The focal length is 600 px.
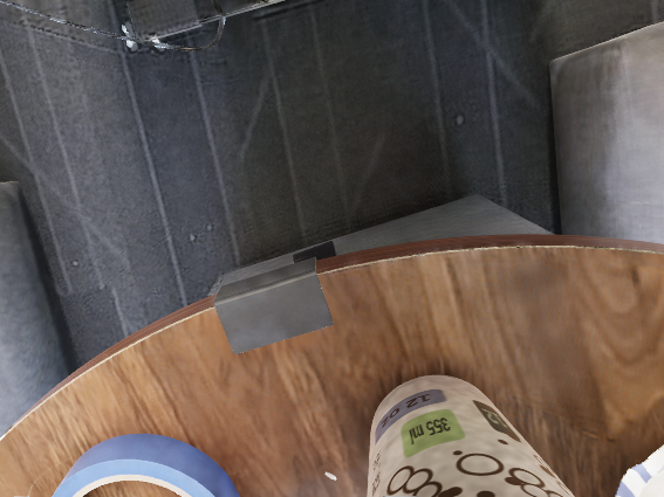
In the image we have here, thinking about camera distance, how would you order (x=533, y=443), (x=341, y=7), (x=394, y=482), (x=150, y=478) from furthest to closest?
1. (x=341, y=7)
2. (x=533, y=443)
3. (x=150, y=478)
4. (x=394, y=482)

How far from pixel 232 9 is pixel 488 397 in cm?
94.8

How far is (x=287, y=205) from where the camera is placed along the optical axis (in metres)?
1.297

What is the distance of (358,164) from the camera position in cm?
128.1

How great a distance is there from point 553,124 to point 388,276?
1.109 metres

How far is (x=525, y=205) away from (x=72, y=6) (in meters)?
1.017

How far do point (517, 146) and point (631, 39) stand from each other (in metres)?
0.351

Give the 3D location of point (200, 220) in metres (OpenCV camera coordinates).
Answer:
(-0.290, -0.061, 1.301)

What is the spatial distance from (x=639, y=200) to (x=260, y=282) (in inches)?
35.78

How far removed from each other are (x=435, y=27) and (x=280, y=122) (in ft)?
1.147

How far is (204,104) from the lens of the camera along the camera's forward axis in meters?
1.248

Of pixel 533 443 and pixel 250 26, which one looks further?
pixel 250 26

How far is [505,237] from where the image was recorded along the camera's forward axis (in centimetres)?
28.7

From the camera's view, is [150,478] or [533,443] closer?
[150,478]

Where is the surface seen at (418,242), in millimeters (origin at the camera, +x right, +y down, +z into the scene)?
(40, -2, 292)

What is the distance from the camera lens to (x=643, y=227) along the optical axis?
103.0 cm

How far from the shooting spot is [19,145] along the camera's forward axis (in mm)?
1259

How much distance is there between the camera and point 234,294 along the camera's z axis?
0.898 feet

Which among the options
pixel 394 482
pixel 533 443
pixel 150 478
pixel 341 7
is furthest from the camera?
pixel 341 7

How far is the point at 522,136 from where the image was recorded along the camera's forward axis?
127.5cm

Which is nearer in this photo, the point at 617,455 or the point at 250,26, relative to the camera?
the point at 617,455

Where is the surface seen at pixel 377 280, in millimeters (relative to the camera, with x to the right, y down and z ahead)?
(20, 14, 273)

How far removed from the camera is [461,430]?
22.1 centimetres
